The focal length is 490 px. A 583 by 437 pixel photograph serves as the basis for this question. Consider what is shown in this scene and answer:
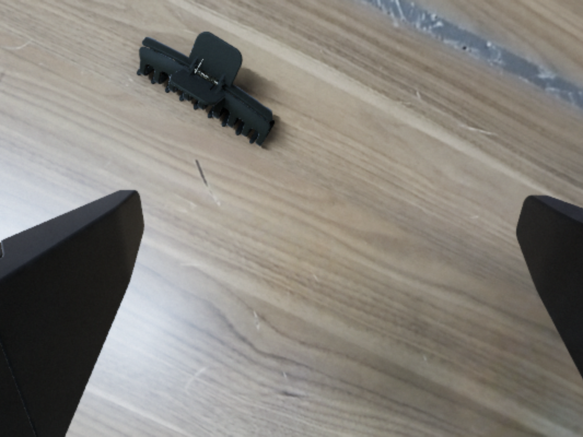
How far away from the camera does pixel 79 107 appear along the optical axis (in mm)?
348

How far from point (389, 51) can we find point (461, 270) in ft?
0.600

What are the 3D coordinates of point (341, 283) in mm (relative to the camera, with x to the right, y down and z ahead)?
(37, 49, 364)

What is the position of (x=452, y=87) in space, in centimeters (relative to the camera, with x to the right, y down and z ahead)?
(13.1, -10.6, 40.1)

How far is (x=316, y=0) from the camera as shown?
1.284 feet

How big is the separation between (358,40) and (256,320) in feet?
0.768

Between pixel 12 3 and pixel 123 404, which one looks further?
pixel 12 3

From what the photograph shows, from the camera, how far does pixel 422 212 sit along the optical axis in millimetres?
383

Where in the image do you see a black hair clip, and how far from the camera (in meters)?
(210, 84), 0.328 meters

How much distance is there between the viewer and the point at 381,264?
37.1cm

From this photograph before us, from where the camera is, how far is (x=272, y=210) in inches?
14.27

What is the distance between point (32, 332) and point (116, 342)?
0.281 m

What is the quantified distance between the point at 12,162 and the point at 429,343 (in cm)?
33.0

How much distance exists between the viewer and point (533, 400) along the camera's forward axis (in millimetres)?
377

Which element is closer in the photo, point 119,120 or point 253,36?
point 119,120

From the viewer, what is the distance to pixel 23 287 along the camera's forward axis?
0.226ft

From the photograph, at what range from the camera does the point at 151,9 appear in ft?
1.205

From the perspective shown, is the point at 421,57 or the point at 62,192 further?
the point at 421,57
